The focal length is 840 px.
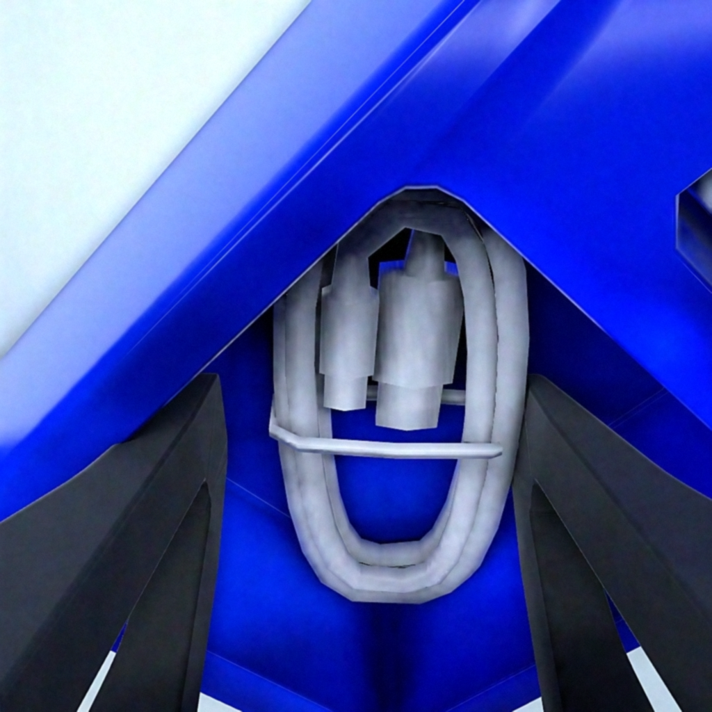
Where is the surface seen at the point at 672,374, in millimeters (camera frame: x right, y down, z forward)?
(30, 2, 80)

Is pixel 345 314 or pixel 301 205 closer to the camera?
pixel 301 205

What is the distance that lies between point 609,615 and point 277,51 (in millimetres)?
73

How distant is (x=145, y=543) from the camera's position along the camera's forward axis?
7.6cm

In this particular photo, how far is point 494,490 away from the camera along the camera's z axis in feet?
0.374

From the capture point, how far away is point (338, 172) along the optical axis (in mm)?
67

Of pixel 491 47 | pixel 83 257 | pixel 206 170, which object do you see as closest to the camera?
pixel 491 47

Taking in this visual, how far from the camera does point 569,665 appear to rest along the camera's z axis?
9.4 cm

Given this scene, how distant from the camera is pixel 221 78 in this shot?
9.4 centimetres

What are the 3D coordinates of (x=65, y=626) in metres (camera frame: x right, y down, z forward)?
(-0.020, 0.019, 0.058)

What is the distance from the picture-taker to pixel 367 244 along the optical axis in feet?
0.300

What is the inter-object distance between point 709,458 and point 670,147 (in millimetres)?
54

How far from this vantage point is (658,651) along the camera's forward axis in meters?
0.065

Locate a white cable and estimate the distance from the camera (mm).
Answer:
[385, 345], 104 mm

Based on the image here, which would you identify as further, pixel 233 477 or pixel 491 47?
pixel 233 477

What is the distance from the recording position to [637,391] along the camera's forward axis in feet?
0.385

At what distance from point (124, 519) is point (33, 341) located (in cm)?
4.6
